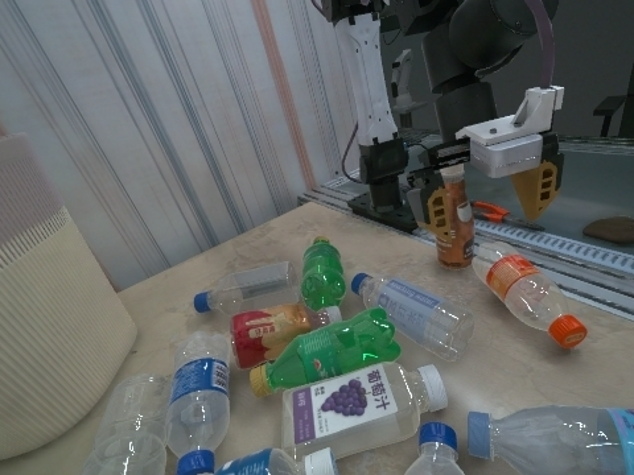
For the green plastic bottle at (355, 346) and the beige bin at (40, 309), whose distance to the camera is larger?
A) the green plastic bottle
B) the beige bin
B
Tell me how far into the scene the clear plastic bottle at (514, 271) sits, measured from the camera.
A) 1175 mm
B) 528 mm
C) 354 mm
D) 788 mm
C
Which is at less depth: the surface at (494, 194) or the surface at (564, 399)?
A) the surface at (564, 399)
B) the surface at (494, 194)
A
